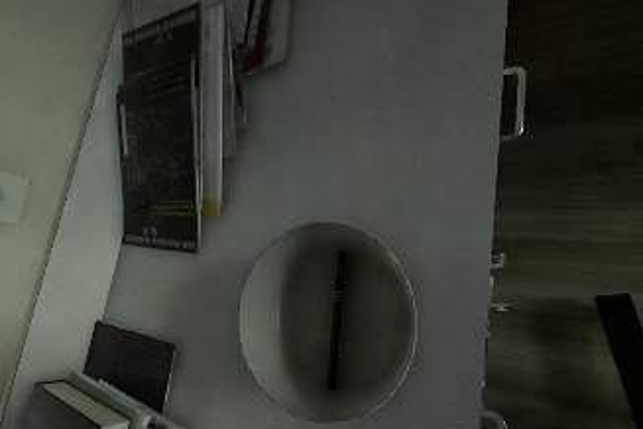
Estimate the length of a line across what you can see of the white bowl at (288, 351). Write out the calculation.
Physical size ≈ 17.4 cm
Opposite edges: (327, 220), (327, 423)
Apparent size = 423 − 220 = 203 px
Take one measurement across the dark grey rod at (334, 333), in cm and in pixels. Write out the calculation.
Physical size ≈ 8.3 cm
Opposite edges: (331, 389), (337, 301)
Apparent size = √((337 − 331)² + (389 − 301)²) = 88 px
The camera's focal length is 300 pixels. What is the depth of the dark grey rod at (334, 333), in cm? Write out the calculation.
Depth = focal length × physical size / apparent size = 300 × 8.3 / 88 = 28.3 cm
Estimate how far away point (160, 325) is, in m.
0.454
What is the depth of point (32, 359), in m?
0.450
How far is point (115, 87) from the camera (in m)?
0.527
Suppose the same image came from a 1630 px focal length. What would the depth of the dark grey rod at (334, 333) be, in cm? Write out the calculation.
Depth = focal length × physical size / apparent size = 1630 × 8.3 / 88 = 153.7 cm
